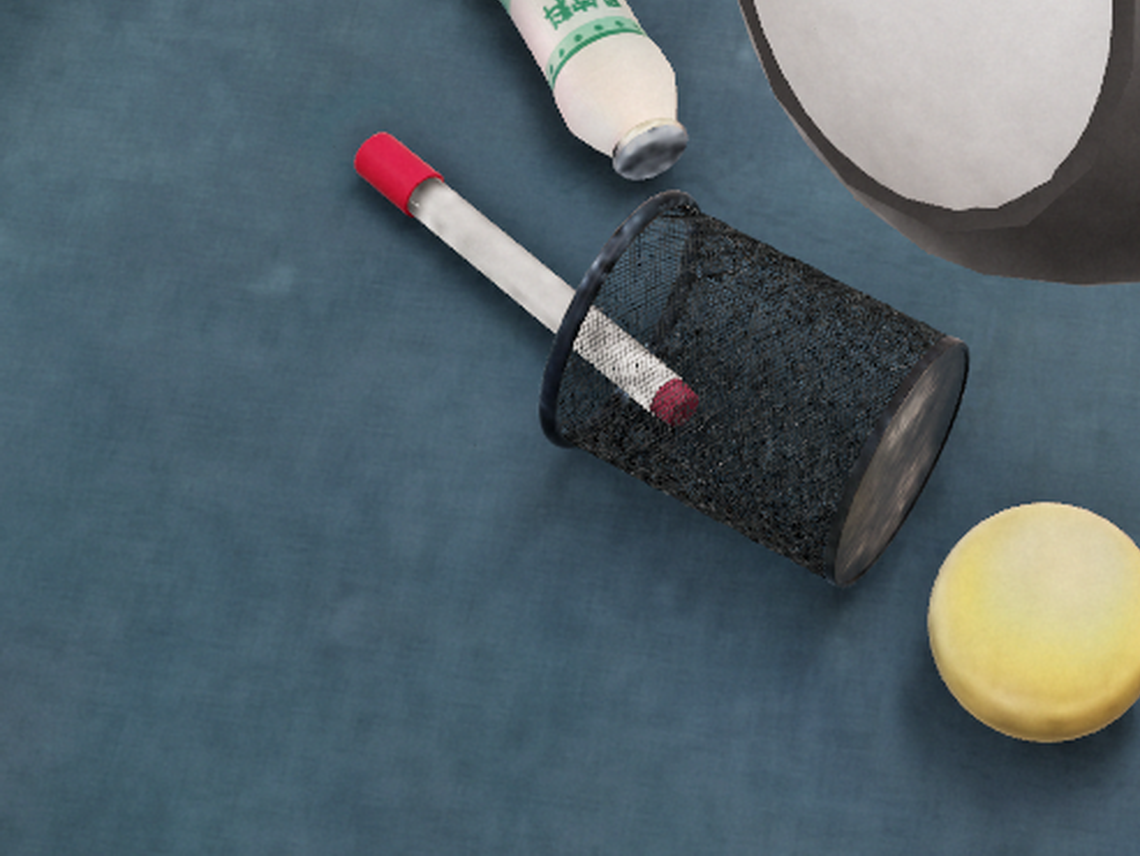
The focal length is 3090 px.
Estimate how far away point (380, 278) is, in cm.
96.7
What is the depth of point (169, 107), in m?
1.007
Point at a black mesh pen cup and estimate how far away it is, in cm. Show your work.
Position in the image: (933, 378)
Edge pixels: (691, 507), (812, 266)
Span in pixels = sqrt((812 - 691)^2 + (507 - 266)^2) = 270 px
Real span ≈ 8.2 cm
Distance from the camera = focal length * real span / span in pixels = 3090 * 8.2 / 270 = 93.8 cm
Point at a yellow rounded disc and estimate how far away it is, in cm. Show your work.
Position in the image: (1023, 579)
Edge pixels: (962, 538), (1130, 706)
Span in pixels = sqrt((1130 - 962)^2 + (706 - 538)^2) = 238 px
Real span ≈ 6.5 cm
Distance from the camera = focal length * real span / span in pixels = 3090 * 6.5 / 238 = 84.4 cm
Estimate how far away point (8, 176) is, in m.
0.986
